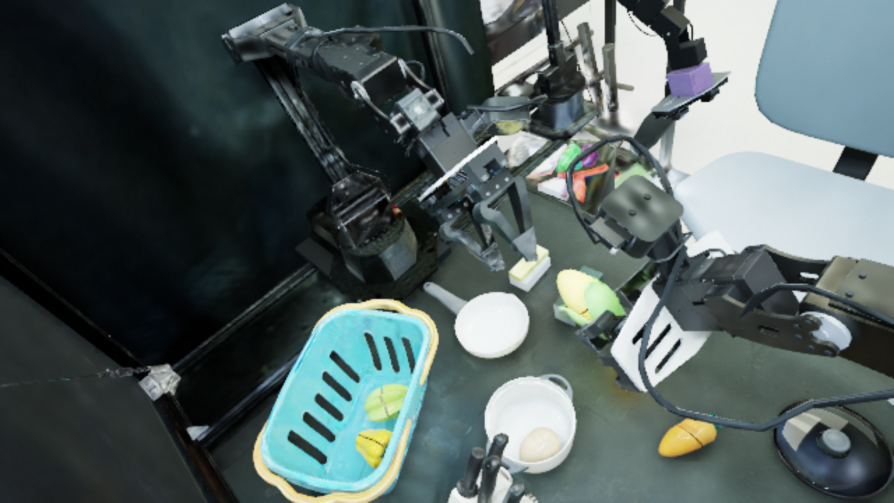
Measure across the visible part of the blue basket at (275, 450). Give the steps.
True size: about 18.9 cm
Opposite edges: (284, 381), (416, 425)
Apparent size = sqrt((416 - 284)^2 + (425 - 381)^2) = 139 px
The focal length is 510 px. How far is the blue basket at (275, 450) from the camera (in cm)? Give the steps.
Distance from the camera = focal length * true size / apparent size = 510 * 18.9 / 139 = 69.3 cm
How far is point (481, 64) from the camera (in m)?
1.204
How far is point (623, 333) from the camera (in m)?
0.374
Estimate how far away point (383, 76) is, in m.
0.484
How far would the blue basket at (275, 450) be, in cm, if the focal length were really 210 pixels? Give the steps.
Distance from the camera = focal length * true size / apparent size = 210 * 18.9 / 139 = 28.6 cm
